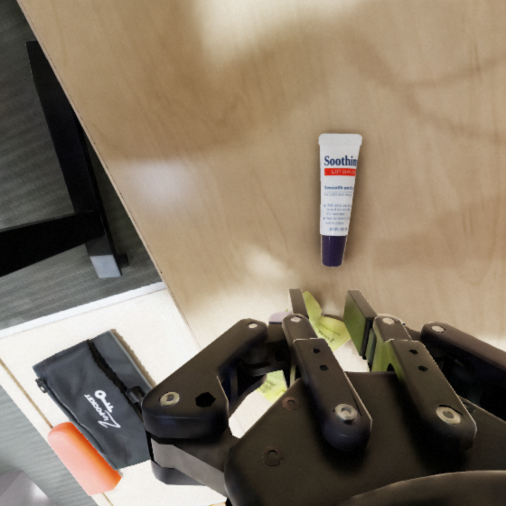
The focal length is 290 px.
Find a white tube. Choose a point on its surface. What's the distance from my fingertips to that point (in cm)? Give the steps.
Where the fingertips would meet: at (323, 305), depth: about 17.1 cm
White tube: at (343, 155), depth: about 18.3 cm
Forward = object depth - fingertip depth = 18.3 - 17.1 = 1.2 cm
Right of the fingertips: about 1.6 cm
Down from the fingertips: about -9.4 cm
Distance = sqrt(forward^2 + right^2 + down^2) = sqrt(1.2^2 + 1.6^2 + (-9.4)^2) = 9.6 cm
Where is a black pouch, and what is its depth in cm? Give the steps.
Pixel: (113, 385)
Opposite edges: (67, 348), (147, 460)
Apparent size = sqrt((147 - 67)^2 + (460 - 348)^2) = 138 px
Actual size: about 16.9 cm
Distance from the camera = focal length * actual size / apparent size = 290 * 16.9 / 138 = 35.5 cm
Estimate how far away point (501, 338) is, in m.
0.239
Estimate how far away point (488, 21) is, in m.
0.164
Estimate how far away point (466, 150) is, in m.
0.188
